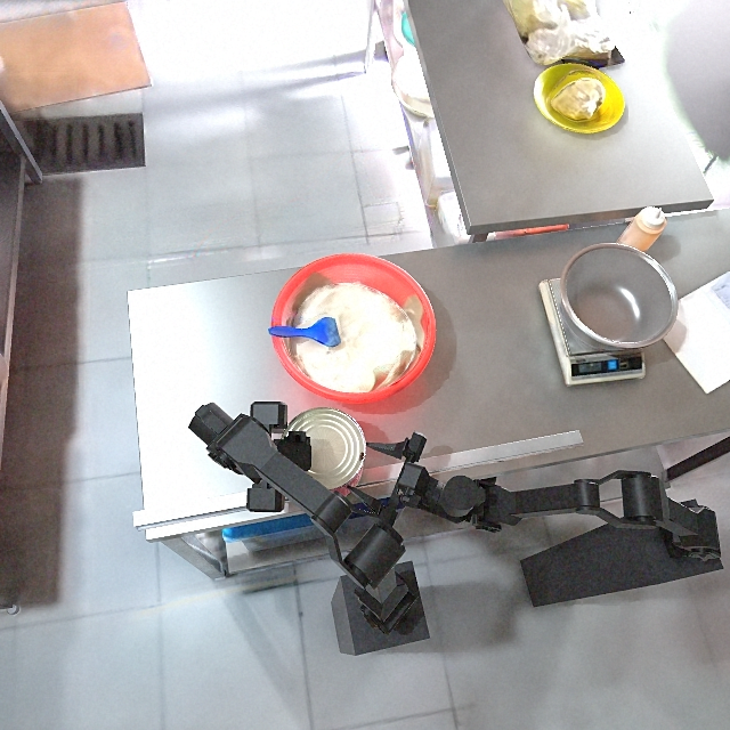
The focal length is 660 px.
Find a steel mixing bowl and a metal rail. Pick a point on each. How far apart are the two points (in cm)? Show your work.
Steel mixing bowl: pixel (629, 292), depth ≈ 143.7 cm
Metal rail: pixel (546, 441), depth ≈ 135.7 cm
Difference in the image plane ≈ 37.5 cm
Depth difference = 143.7 - 135.7 = 8.0 cm
Total distance = √(difference in the image plane² + depth difference²) = √(37.5² + 8.0²) = 38.3 cm
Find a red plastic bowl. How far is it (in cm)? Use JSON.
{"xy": [387, 276], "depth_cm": 137.4}
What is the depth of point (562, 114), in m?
1.593
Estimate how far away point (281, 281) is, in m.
1.475
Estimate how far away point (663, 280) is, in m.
1.361
